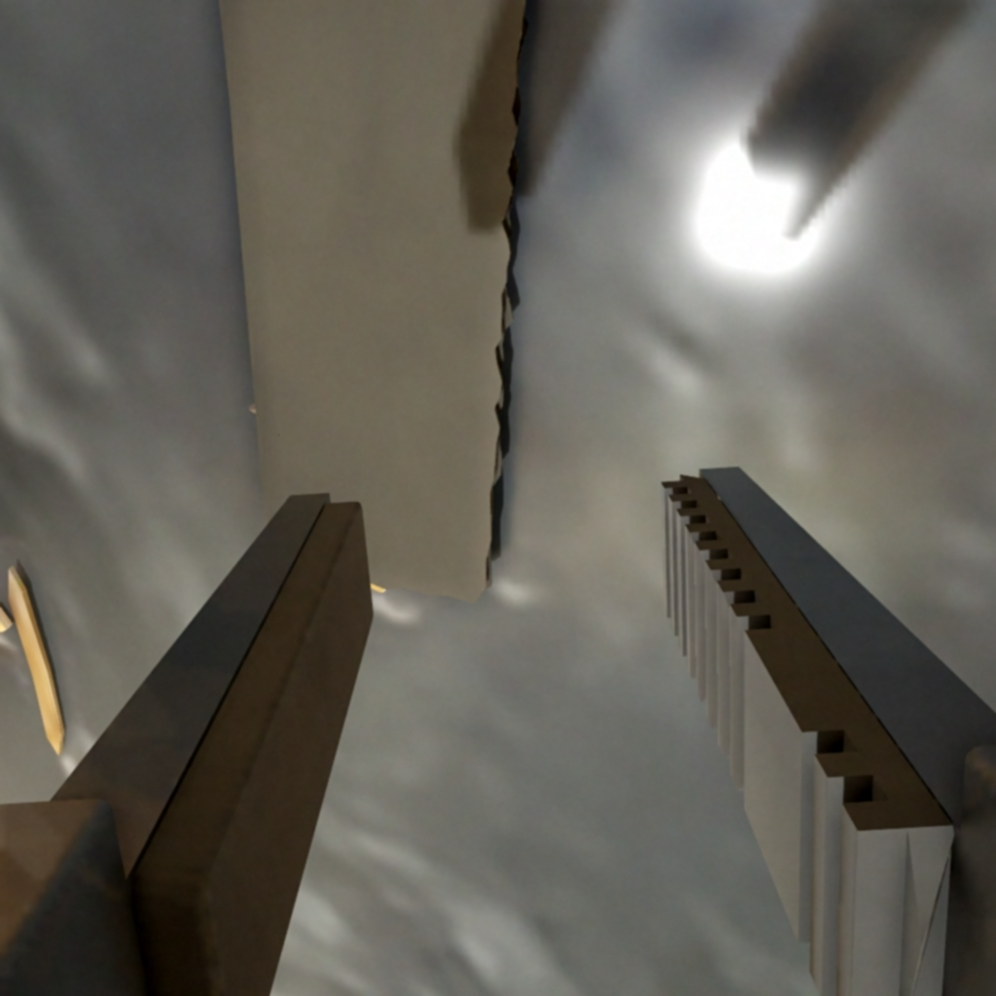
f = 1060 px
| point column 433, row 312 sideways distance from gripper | Left by 10 mm. |
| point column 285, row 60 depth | 124 mm. |
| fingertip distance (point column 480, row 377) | 50 mm. |
